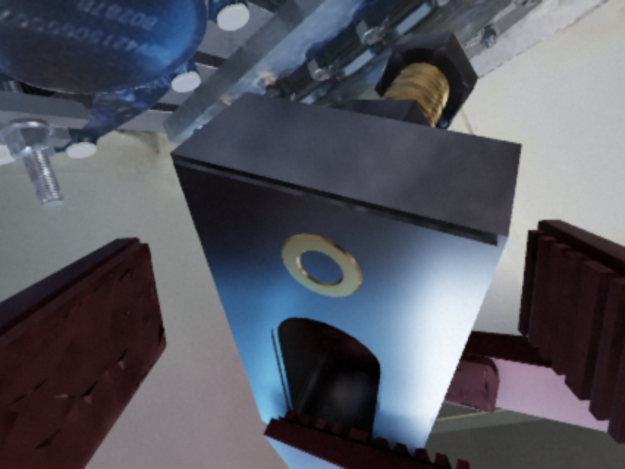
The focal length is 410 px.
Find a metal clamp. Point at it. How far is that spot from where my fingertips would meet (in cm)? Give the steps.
Where the fingertips would meet: at (343, 287), depth ≈ 7.6 cm
Metal clamp: at (304, 232), depth ≈ 4.9 cm
Forward = object depth - fingertip depth = 4.9 - 7.6 = -2.7 cm
Right of the fingertips ≈ -0.5 cm
Down from the fingertips ≈ -1.0 cm
Distance = √(forward² + right² + down²) = √((-2.7)² + (-0.5)² + (-1.0)²) = 2.9 cm
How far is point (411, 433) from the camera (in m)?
0.076
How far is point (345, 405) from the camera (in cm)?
10.3
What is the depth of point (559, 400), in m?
0.091
